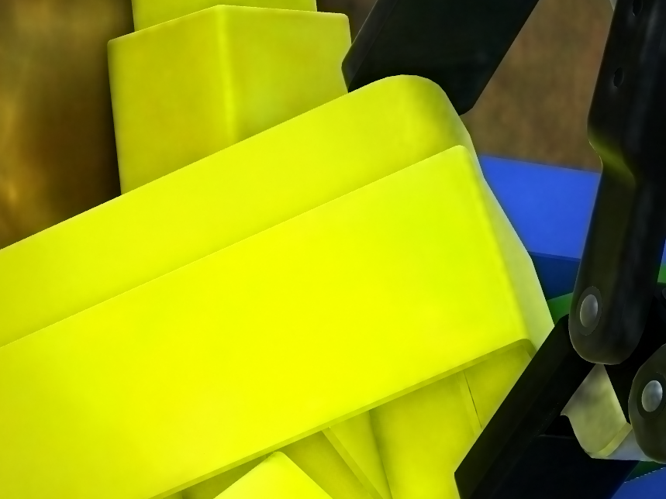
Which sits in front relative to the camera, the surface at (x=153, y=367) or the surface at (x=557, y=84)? the surface at (x=153, y=367)
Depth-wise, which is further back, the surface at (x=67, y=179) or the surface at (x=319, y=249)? the surface at (x=67, y=179)
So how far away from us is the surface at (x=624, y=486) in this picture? 37.8 cm
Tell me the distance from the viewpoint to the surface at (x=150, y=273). 39.4 cm
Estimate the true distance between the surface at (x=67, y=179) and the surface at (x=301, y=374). 10.3 cm
